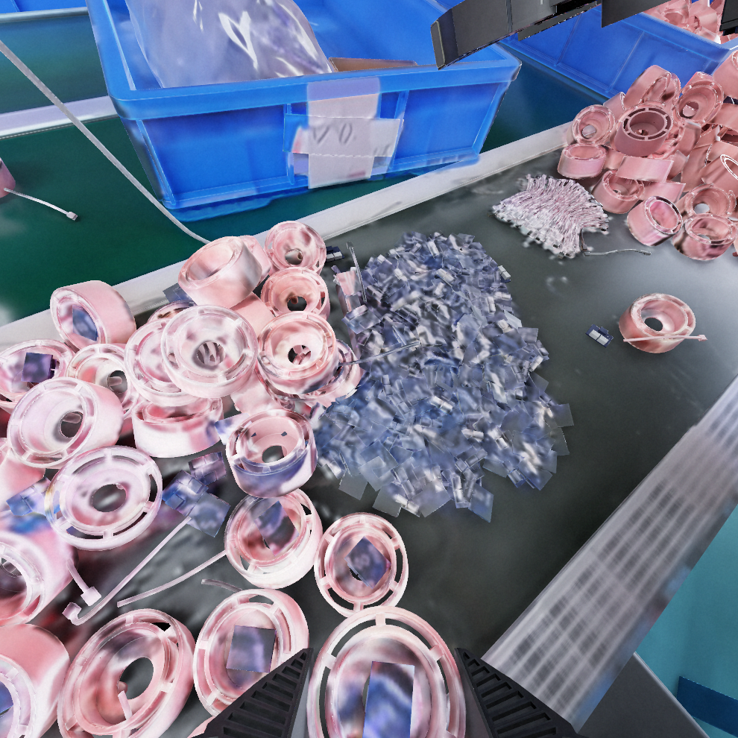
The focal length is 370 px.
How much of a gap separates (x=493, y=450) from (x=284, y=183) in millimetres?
359

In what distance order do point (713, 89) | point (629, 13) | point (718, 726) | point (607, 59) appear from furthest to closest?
point (718, 726) → point (607, 59) → point (713, 89) → point (629, 13)

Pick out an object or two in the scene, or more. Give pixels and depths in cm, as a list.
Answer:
- empty housing (575, 168): 49.8 cm
- pink housing (411, 681): 13.5 cm

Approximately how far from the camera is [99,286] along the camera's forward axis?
268mm

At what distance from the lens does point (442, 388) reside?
30.2 cm

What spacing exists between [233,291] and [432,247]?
0.690ft

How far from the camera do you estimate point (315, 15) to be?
704mm

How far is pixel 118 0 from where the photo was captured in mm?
614

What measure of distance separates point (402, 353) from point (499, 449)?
0.354 feet

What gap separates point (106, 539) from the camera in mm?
201

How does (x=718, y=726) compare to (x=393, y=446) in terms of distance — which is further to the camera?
(x=718, y=726)

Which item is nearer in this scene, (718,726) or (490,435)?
(490,435)

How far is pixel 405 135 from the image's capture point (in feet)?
1.458

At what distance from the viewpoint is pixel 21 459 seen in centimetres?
21.7

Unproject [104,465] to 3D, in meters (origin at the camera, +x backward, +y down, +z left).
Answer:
(-0.225, 0.059, 0.161)

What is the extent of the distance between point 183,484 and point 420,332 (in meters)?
0.207

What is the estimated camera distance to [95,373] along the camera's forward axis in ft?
0.881

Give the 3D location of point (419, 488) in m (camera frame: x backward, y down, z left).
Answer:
(-0.264, 0.086, -0.036)
